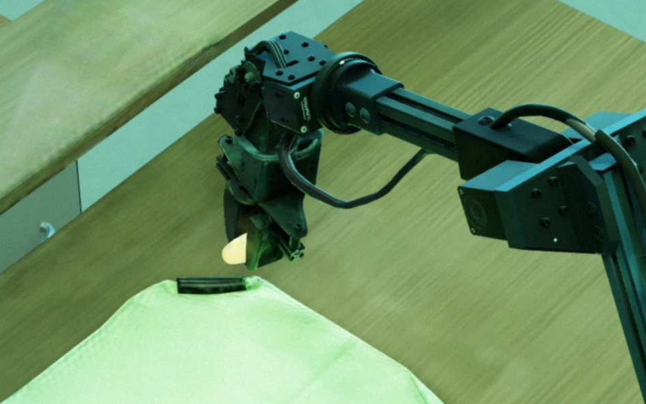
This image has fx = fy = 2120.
Query: From where this photo was taken, how far away is the spot at pixel column 596, row 275 in feet? No need to be exact.
Result: 5 ft.
Query: Range to the spot at pixel column 549, row 299 in feet? No need to be exact.
Result: 5 ft.
Query: checking depth order, the spot at pixel column 157, row 325 or the spot at pixel column 495, row 218 nearer the camera?
Result: The spot at pixel column 495, row 218.
